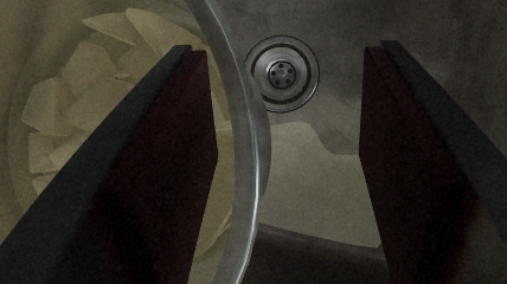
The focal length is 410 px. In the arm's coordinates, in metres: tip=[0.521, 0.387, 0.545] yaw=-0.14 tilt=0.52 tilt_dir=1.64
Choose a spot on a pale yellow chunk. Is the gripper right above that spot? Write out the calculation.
Pale yellow chunk: pixel (46, 105)
Going straight down, the gripper lands at: (335, 122)
Offset right in the picture ≈ -0.138 m
Offset up in the picture ≈ 0.008 m
Picture right, in the arm's axes = (cos(yaw), sin(yaw)) = (cos(-0.14), sin(-0.14)) = (0.990, -0.140)
Picture up, in the arm's axes = (-sin(yaw), cos(yaw)) = (0.140, 0.990)
Move = offset right * picture right + offset up * picture up = -0.138 * (0.990, -0.140) + 0.008 * (0.140, 0.990) = (-0.136, 0.027) m
Target = tip + move = (0.521, 0.387) + (-0.136, 0.027) = (0.385, 0.414) m
Length of the move = sqrt((-0.136)^2 + 0.027^2) = 0.139 m
Lined up (within 0.02 m)? 0.139 >= 0.02, so no
